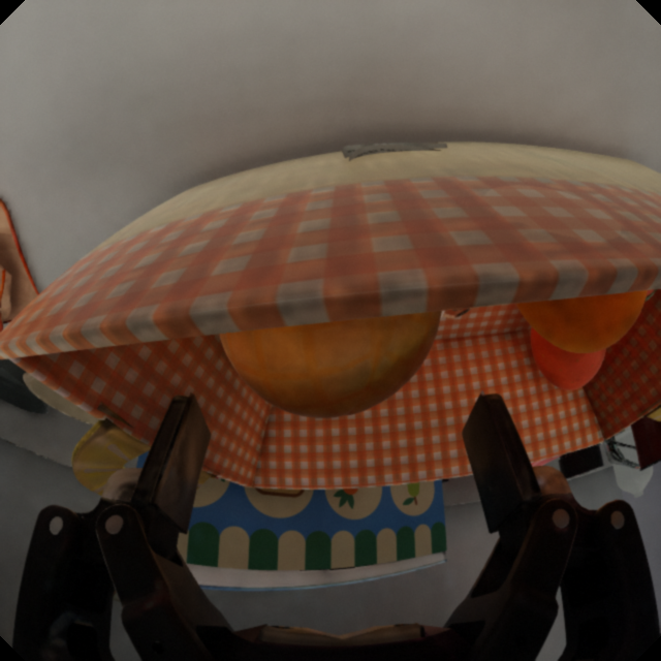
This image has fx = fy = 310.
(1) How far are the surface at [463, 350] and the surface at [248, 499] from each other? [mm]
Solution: 186mm
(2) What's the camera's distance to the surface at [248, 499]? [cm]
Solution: 19.6cm
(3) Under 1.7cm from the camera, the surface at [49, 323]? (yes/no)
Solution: no
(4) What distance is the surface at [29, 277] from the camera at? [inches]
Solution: 5.9in
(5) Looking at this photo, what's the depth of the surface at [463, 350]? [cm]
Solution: 20.1cm
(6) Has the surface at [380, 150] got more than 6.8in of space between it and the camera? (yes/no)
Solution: no
